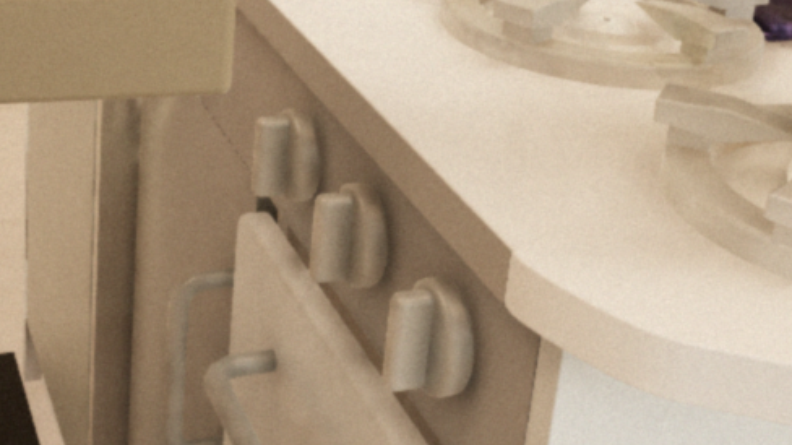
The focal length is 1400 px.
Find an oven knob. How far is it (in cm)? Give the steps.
Location: (297, 177)
Opposite edges: (285, 110), (285, 197)
Apparent size = 197 - 110 = 87 px
Real size: about 3.5 cm
Depth = focal length * real size / apparent size = 1400 * 3.5 / 87 = 56.3 cm
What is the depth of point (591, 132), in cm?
46.1
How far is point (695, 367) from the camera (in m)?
0.339
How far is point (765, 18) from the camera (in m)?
0.591
